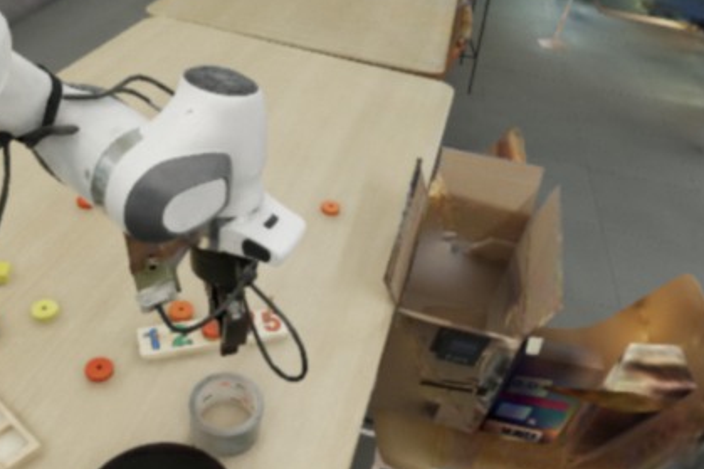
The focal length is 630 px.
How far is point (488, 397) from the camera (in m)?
1.10
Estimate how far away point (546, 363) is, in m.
1.04
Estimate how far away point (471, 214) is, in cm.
128.1
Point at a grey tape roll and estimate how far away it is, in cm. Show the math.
Location: (210, 441)
Edges: (225, 371), (225, 457)
Size in pixels = 457 - 371 = 86 px
Actual size ≈ 10.6 cm
Distance from the camera = focal length · actual size / size in pixels = 630 · 10.6 / 86 = 77.7 cm
